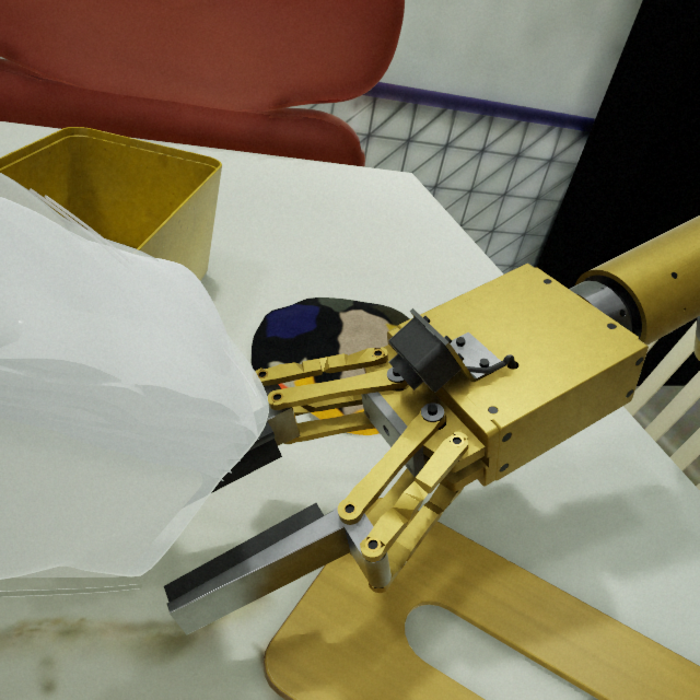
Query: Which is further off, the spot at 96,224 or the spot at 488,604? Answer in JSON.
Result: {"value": "spot at 96,224"}
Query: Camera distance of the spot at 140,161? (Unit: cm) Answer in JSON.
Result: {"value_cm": 49.4}
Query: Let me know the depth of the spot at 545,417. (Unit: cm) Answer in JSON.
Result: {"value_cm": 26.7}
